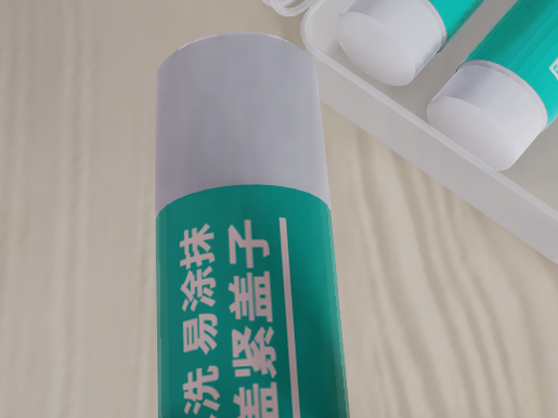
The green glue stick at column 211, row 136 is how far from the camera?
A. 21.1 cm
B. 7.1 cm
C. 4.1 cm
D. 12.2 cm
D
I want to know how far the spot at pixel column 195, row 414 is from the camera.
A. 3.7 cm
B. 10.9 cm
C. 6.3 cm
B
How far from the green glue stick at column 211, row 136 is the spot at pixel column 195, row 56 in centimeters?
1.4 cm.
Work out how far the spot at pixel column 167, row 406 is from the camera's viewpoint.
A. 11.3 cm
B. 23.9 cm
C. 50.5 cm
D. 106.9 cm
A
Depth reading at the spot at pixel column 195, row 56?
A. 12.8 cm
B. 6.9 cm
A
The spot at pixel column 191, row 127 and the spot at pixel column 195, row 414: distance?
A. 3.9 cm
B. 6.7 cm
A
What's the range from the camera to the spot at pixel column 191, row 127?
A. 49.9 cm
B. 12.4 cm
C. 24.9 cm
B
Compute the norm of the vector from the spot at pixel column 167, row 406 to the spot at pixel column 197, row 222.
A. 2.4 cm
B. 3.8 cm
A
